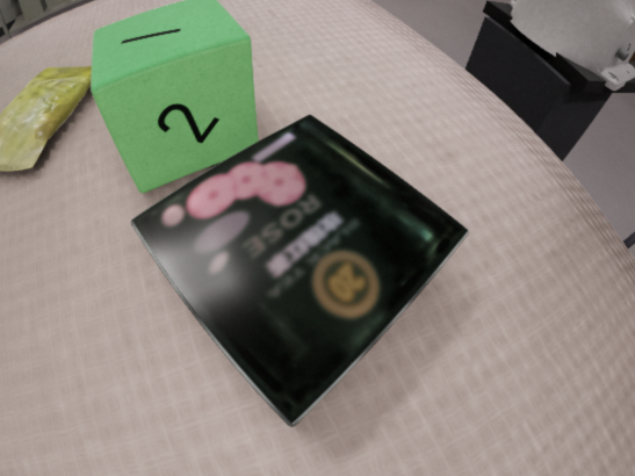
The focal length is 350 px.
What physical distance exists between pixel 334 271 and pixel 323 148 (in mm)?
54

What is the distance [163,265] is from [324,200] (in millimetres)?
60

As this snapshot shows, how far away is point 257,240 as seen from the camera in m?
0.11

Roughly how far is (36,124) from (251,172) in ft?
0.56

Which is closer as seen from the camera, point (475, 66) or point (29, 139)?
point (29, 139)

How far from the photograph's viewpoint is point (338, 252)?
11.3 cm

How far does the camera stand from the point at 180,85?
0.13m

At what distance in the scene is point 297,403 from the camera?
8.8cm

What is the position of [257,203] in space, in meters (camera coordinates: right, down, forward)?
(-0.021, -0.012, 0.122)

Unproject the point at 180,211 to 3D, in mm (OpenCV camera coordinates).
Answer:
(-49, -9, 118)

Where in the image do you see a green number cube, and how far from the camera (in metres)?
(193, 69), 0.125 metres

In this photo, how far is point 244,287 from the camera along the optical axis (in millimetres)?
105

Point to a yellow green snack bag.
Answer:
[55,105]

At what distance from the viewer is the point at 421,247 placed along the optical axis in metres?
0.12

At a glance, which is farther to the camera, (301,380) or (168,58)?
(168,58)

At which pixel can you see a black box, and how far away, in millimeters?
[339,264], 111 millimeters

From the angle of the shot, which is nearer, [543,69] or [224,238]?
[224,238]

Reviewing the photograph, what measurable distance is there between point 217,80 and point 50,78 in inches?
8.11

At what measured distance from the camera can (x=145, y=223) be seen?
0.378ft

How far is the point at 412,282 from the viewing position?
0.357 ft
